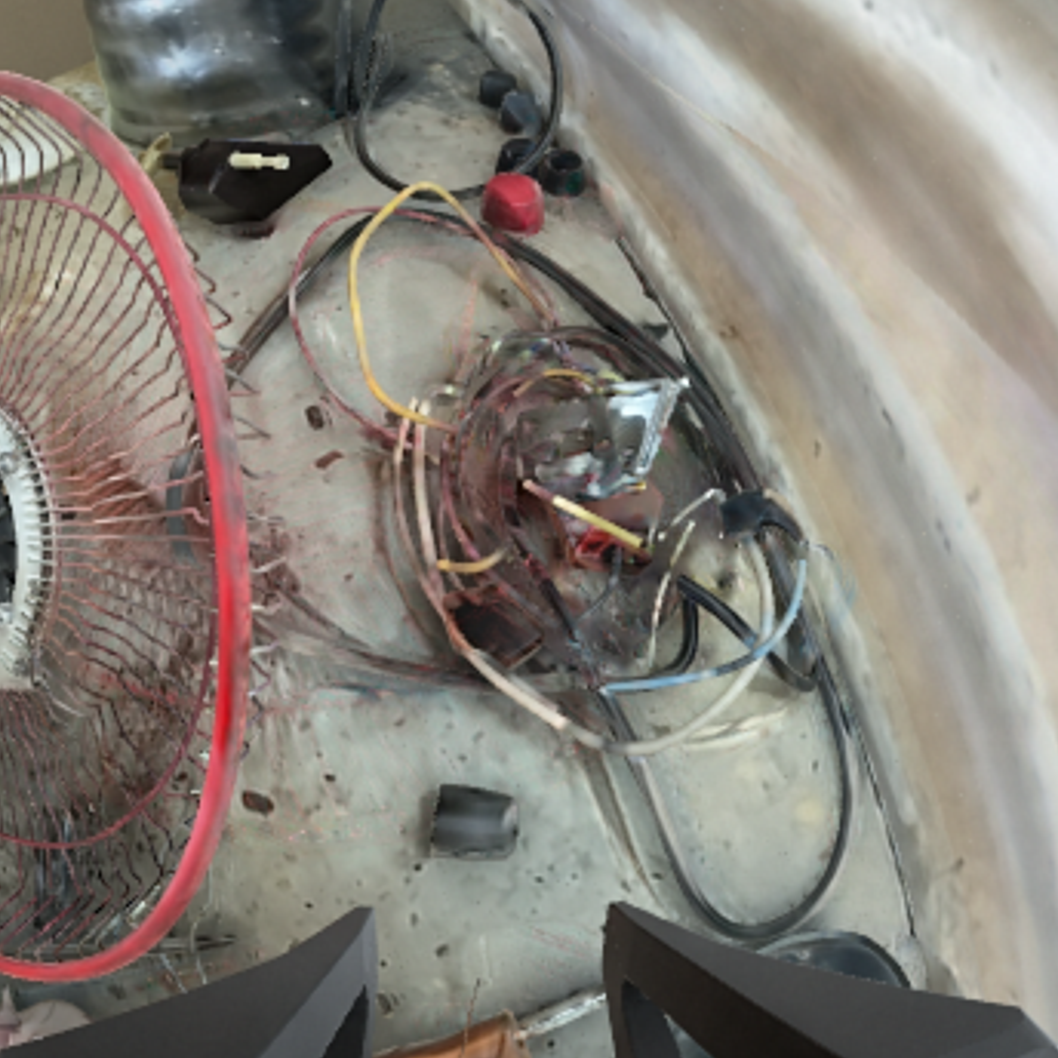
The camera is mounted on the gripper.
Which has the larger distance to the camera, the black angular box or the small dark cylinder?
Answer:
The black angular box
How far does the camera sit from the orange handled nut driver at (490, 1056)? In centimetres, please. Write numbers in words.
Answer:
Eighteen centimetres
Is the small dark cylinder's width under 1 centimetre? (Y/N)
Answer:
N
